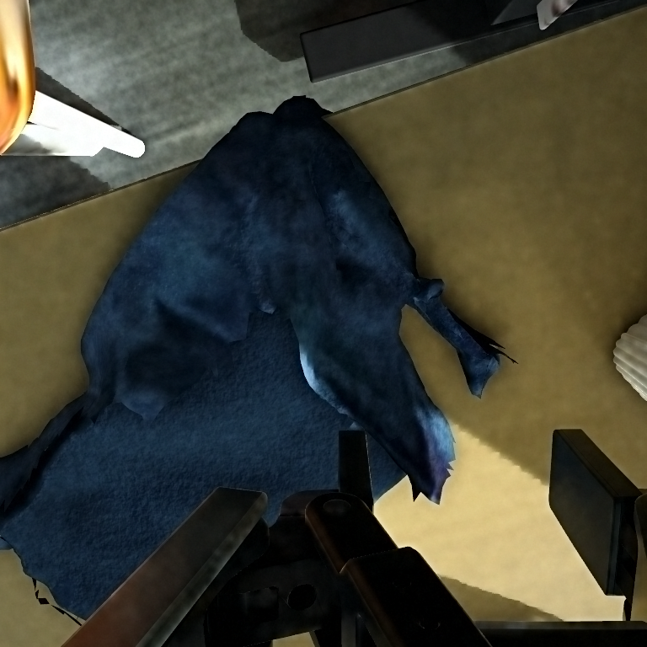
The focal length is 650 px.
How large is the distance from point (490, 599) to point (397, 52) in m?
0.815

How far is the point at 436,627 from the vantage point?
85 millimetres

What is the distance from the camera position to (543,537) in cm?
33.2

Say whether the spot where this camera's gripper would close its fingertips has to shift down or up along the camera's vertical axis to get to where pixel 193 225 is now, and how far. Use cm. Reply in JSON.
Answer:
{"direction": "up", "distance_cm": 7.6}

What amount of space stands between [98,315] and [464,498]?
0.651 feet

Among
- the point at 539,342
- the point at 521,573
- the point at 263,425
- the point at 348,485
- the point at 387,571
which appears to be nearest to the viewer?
the point at 387,571

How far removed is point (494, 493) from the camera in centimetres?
32.7

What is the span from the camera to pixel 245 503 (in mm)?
116

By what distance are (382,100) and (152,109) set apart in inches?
32.18

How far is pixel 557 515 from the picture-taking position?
161mm

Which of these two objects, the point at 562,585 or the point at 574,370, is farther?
the point at 562,585

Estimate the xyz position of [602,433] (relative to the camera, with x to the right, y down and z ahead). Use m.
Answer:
(0.137, 0.054, 0.318)

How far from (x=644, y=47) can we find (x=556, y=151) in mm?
55

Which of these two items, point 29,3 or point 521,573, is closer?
point 521,573

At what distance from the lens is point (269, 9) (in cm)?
97.5

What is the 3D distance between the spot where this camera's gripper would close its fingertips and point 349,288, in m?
0.132

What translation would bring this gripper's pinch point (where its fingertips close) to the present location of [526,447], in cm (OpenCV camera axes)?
(6.6, 2.6, 15.3)

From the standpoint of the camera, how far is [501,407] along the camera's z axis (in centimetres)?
31.7

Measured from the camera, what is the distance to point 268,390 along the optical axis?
0.283m

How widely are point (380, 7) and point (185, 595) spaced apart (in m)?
1.021

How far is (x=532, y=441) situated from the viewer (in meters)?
0.321

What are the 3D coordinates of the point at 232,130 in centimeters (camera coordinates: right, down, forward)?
(-3.9, -8.4, 28.3)

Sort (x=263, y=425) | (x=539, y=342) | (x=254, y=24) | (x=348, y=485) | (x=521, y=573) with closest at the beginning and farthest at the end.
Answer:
(x=348, y=485) → (x=263, y=425) → (x=539, y=342) → (x=521, y=573) → (x=254, y=24)

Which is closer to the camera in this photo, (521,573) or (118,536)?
(118,536)

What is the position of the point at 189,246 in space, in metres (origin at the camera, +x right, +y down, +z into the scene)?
(-0.054, -0.031, 0.263)

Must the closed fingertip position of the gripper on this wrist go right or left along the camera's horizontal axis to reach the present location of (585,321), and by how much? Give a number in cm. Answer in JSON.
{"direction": "right", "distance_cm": 8.9}

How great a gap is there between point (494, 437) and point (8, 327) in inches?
9.60
